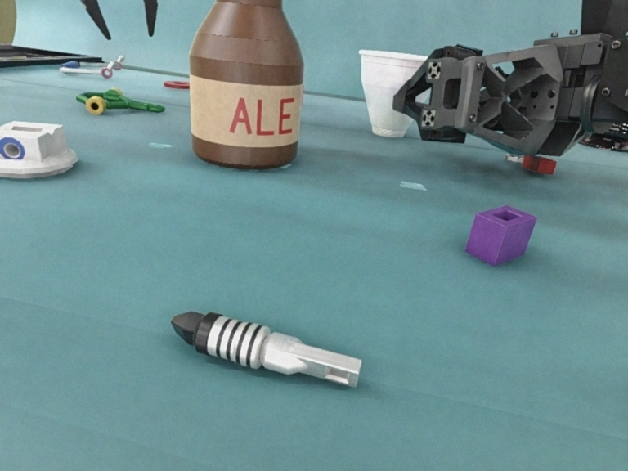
[request] Could you estimate how far the purple block located at (491, 244) is from the camera?
[reply] ~186 millimeters
[request] Could you estimate how far the ring located at (538, 167) is from the camera?
[reply] ~331 millimeters
[request] So how far away from us is the bottle located at (234, 68) in this picture?
[reply] ~247 millimeters
